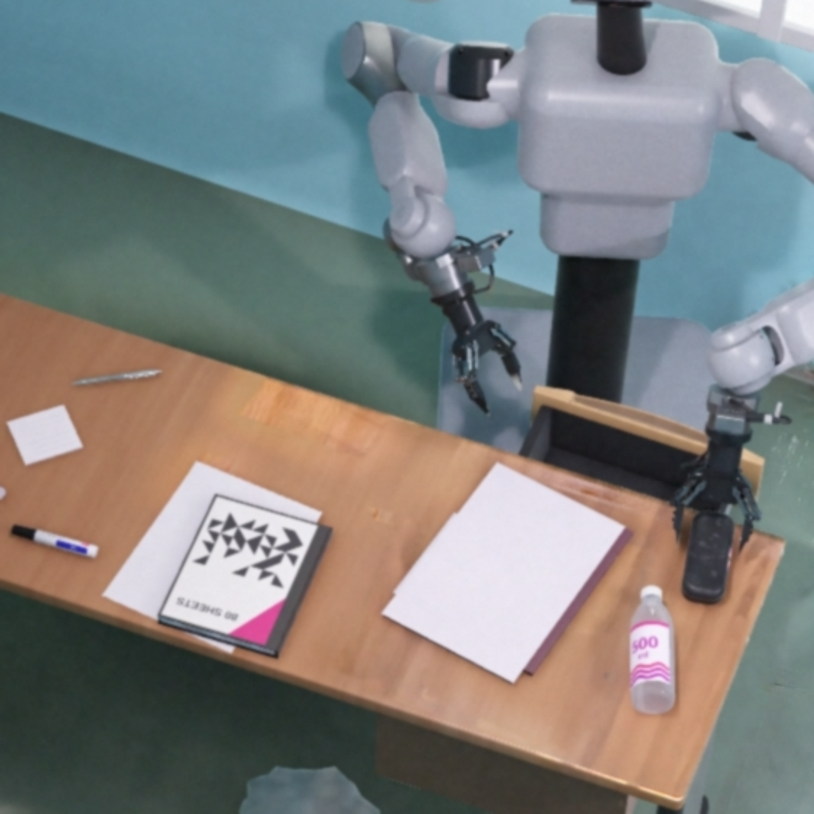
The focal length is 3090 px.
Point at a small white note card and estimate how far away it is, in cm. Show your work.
Position in the image: (48, 426)
Edge pixels: (16, 444), (73, 425)
Size in pixels = sqrt((73 - 16)^2 + (444 - 425)^2) = 60 px
Physical size ≈ 8.9 cm
Depth = focal length * physical size / size in pixels = 3090 * 8.9 / 60 = 458.4 cm
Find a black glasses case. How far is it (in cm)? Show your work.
Position in the image: (713, 542)
Edge pixels: (686, 554), (729, 561)
Size in pixels = sqrt((729 - 686)^2 + (561 - 554)^2) = 44 px
Physical size ≈ 6.3 cm
Depth = focal length * physical size / size in pixels = 3090 * 6.3 / 44 = 442.4 cm
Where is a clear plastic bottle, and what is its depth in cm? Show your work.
Position in the image: (655, 681)
Edge pixels: (630, 653), (674, 653)
Size in pixels = 674 - 630 = 44 px
Physical size ≈ 6.3 cm
Depth = focal length * physical size / size in pixels = 3090 * 6.3 / 44 = 442.4 cm
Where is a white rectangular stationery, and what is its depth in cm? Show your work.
Position in the image: (491, 572)
Edge pixels: (443, 527), (572, 619)
Size in pixels = sqrt((572 - 443)^2 + (619 - 527)^2) = 158 px
Physical size ≈ 24.1 cm
Depth = focal length * physical size / size in pixels = 3090 * 24.1 / 158 = 471.3 cm
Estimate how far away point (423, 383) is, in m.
5.608
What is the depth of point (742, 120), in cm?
451.9
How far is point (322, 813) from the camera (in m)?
4.867
